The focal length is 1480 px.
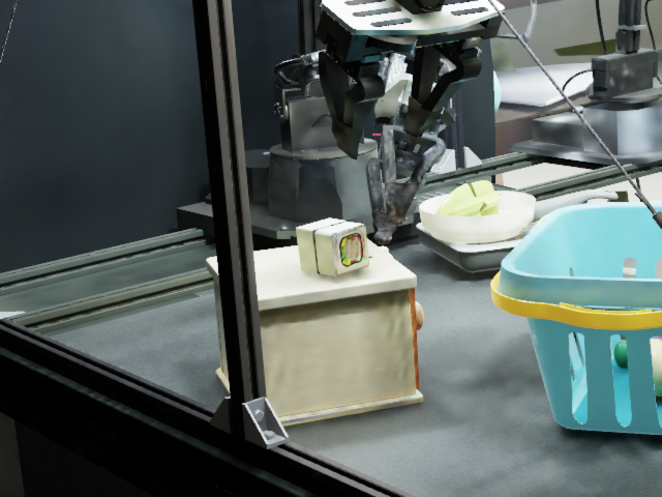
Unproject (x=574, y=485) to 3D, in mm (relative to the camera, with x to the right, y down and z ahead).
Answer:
(166, 161, 1011)

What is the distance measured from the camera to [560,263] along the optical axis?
1.21 metres

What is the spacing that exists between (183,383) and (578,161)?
931 mm

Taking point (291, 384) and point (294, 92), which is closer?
point (291, 384)

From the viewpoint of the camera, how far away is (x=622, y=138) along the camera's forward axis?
6.425 feet

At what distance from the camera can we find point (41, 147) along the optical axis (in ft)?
5.41

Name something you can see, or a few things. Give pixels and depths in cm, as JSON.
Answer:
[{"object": "white rectangular block", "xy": [302, 240], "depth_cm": 118.3}, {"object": "pan", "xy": [464, 227], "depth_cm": 151.0}, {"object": "light blue basket", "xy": [533, 289], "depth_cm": 104.8}]

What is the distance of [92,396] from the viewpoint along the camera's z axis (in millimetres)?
1270

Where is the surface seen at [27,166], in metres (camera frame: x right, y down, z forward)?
(-0.336, -0.091, 1.642)

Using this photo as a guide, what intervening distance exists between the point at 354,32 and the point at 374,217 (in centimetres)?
32.8

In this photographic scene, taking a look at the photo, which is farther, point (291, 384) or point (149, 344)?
point (149, 344)

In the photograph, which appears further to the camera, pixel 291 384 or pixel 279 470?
pixel 291 384

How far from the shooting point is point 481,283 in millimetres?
1515

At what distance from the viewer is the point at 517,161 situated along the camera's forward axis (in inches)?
81.47

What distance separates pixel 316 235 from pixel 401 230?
508mm

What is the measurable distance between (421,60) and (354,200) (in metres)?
0.53

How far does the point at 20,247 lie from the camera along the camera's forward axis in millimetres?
1670

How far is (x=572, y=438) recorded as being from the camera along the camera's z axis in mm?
1092
